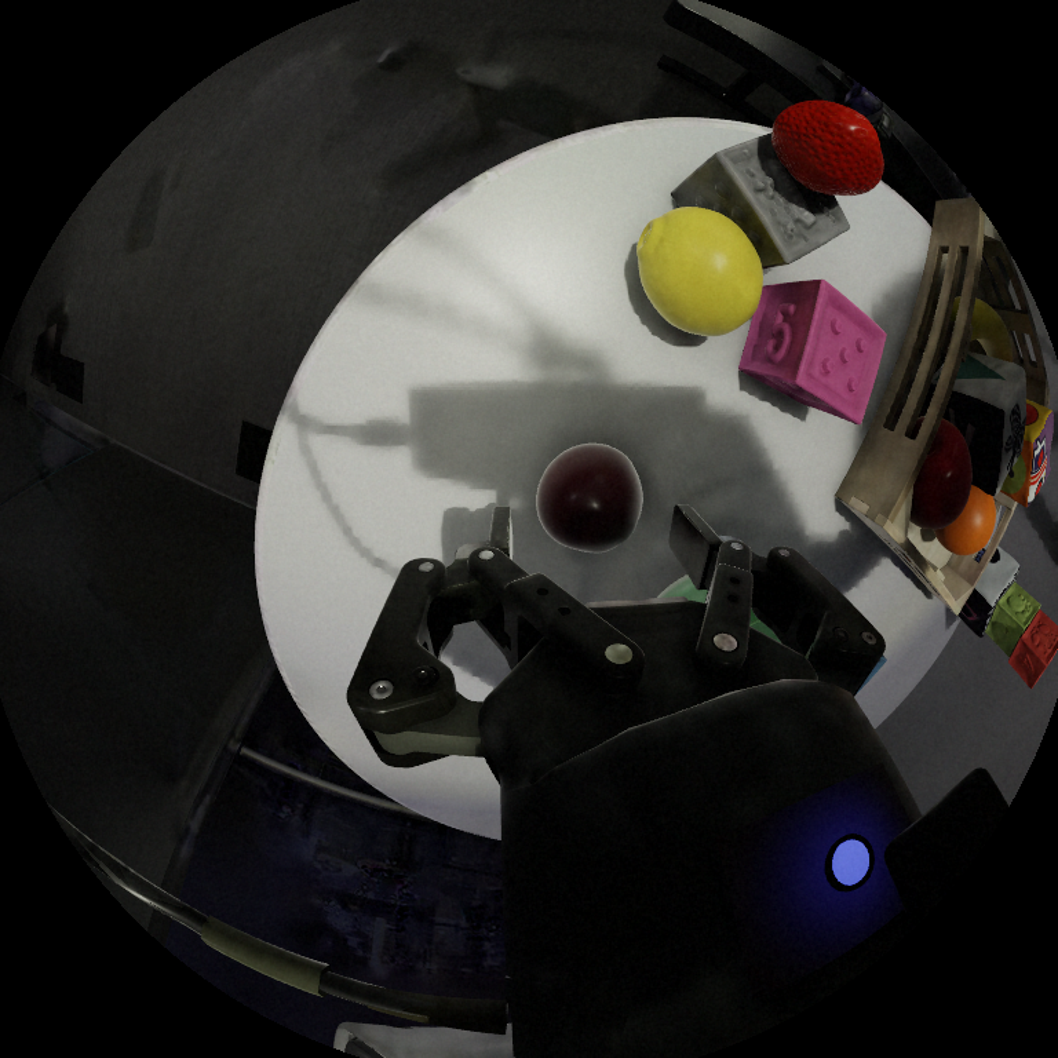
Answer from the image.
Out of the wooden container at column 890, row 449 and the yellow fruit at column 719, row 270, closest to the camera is the yellow fruit.
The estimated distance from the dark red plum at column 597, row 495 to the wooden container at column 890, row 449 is 211 millimeters.
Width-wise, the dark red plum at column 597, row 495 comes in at 49 millimeters.
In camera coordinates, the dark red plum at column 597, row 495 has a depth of 155 millimeters.
